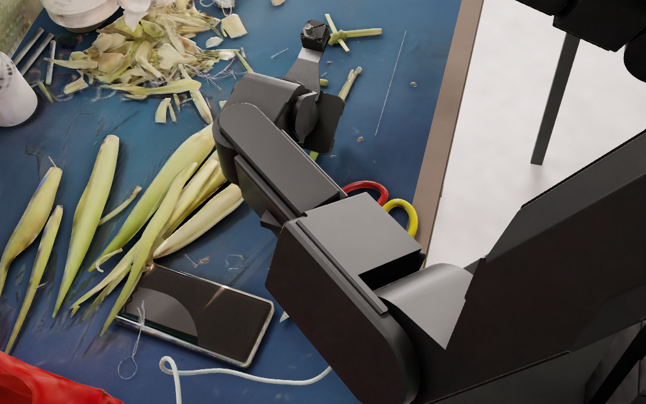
What depth does the camera see the black phone at pixel [209, 305] at? In cm, please.

Approximately 82.3 cm.

Estimate the camera's range to the broad green husk at pixel [92, 193]. In cm, please.

Approximately 90.8 cm.

So how far away from us is the surface at [380, 393] in this picture? In cm, please.

Approximately 55.9 cm.

The surface at [626, 43] vs the surface at [373, 62]: is the first one farther from the camera? Return a boolean.

False

What's farther from the viewpoint: the surface at [554, 369] or the surface at [57, 197]?

The surface at [554, 369].

Could you tell me how far apart the broad green husk at pixel [92, 193] and the black phone at pixel [209, 305] really are? In cm, please.

Approximately 21.7 cm.

